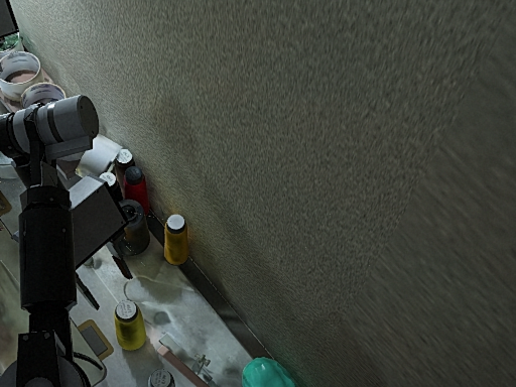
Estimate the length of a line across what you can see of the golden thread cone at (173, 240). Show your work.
True span ≈ 3.7 cm
Edges: (165, 240), (187, 240)
Span in pixels = 187 - 165 = 22 px
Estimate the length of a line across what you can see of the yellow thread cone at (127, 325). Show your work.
True span ≈ 4.6 cm
Edges: (115, 328), (143, 322)
Span in pixels = sqrt((143 - 115)^2 + (328 - 322)^2) = 29 px
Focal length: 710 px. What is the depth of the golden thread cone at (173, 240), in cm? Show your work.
Depth = focal length * true span / span in pixels = 710 * 3.7 / 22 = 119.4 cm
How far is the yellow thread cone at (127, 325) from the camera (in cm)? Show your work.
Depth = focal length * true span / span in pixels = 710 * 4.6 / 29 = 112.6 cm
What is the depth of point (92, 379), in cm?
117.3
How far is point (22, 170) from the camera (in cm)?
90.4
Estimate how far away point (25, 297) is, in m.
0.794
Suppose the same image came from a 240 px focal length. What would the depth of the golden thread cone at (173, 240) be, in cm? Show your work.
Depth = focal length * true span / span in pixels = 240 * 3.7 / 22 = 40.4 cm
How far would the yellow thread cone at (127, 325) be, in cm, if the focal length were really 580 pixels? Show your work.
Depth = focal length * true span / span in pixels = 580 * 4.6 / 29 = 92.0 cm
